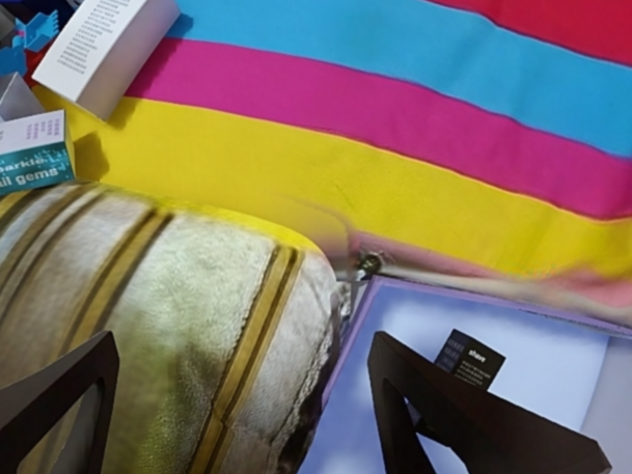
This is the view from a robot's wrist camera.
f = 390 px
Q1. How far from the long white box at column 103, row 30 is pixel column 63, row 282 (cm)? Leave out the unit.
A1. 13.5

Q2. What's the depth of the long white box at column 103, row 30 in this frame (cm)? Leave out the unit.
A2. 16.4

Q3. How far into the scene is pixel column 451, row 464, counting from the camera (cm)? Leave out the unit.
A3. 30.7

